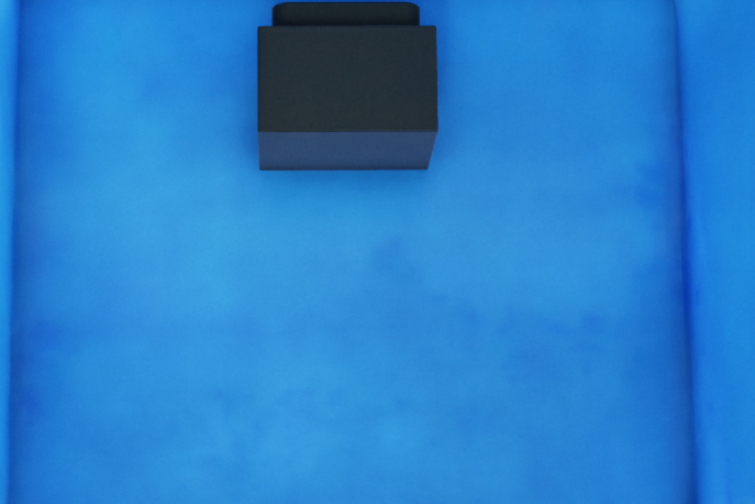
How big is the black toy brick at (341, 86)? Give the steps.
Physical span ≈ 3.2 cm
Edges: (257, 86), (437, 86)
Span in pixels = 437 − 257 = 180 px
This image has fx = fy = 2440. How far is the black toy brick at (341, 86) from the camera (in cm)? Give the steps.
Distance from the camera = focal length × physical span / span in pixels = 2440 × 3.2 / 180 = 43.4 cm
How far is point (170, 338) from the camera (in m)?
0.45
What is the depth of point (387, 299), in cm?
45.2
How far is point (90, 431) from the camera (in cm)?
44.6
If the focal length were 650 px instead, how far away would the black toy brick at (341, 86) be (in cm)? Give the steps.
Distance from the camera = focal length × physical span / span in pixels = 650 × 3.2 / 180 = 11.6 cm
